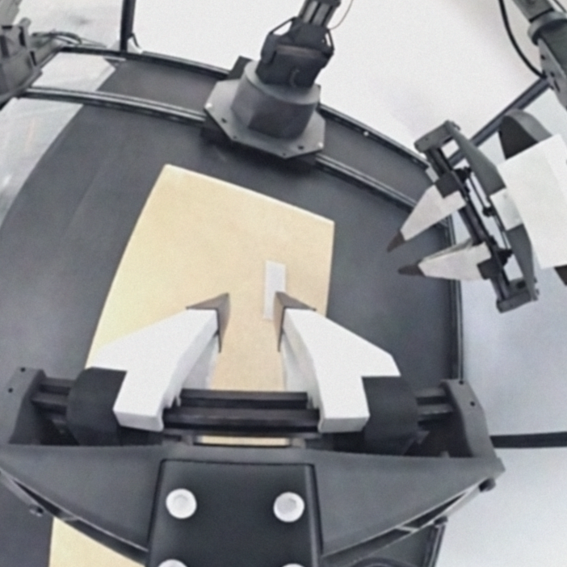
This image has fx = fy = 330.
**Left or right: which way must the jaws travel to line up with pixel (367, 220)?
A: right
B: left**
A

**How far apart are the fingertips and pixel (220, 279)?
A: 36cm
B: 12cm
C: 21cm
D: 7cm**
B

**Along the gripper's pointing direction, would pixel (367, 220) lie beyond a 88cm advance?
A: Yes
B: No**
B

